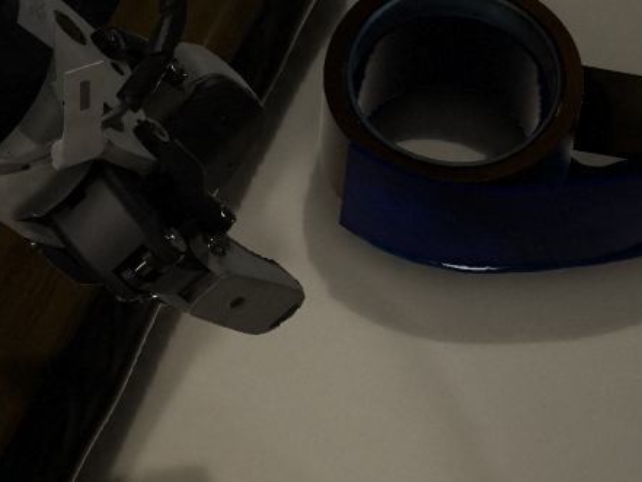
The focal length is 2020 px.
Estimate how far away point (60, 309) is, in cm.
68.1
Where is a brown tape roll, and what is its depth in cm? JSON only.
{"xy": [564, 104], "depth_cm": 71.3}
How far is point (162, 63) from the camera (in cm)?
49.2
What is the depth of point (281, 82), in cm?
78.8
